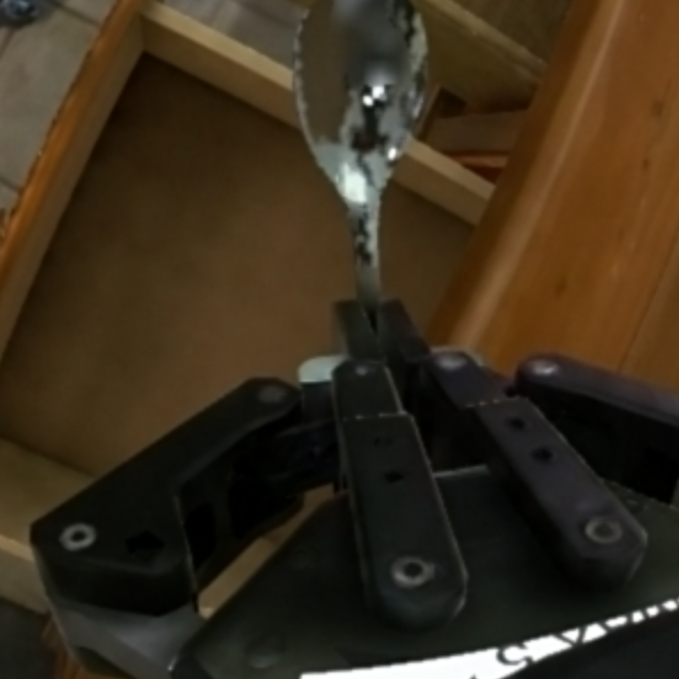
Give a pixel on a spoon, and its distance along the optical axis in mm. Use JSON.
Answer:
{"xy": [341, 69], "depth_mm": 144}

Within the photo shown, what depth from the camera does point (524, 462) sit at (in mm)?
91

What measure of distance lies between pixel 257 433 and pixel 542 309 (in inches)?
7.31

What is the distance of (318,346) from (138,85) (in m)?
0.24

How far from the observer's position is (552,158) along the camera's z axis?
0.814 feet

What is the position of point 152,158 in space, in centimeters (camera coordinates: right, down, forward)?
(-13.4, -12.7, 43.0)

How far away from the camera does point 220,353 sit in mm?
485

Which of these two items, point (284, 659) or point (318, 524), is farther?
point (318, 524)

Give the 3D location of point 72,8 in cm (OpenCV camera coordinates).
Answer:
(-44.4, -54.1, 89.1)

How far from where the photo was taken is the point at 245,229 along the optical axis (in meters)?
0.46

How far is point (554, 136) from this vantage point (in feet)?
0.82

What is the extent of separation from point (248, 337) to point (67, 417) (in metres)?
0.16

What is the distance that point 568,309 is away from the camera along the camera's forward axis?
26.7 centimetres

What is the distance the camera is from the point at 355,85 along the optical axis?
0.15 m

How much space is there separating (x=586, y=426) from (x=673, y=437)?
2.3 cm

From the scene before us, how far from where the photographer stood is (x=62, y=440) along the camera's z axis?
47.0 cm
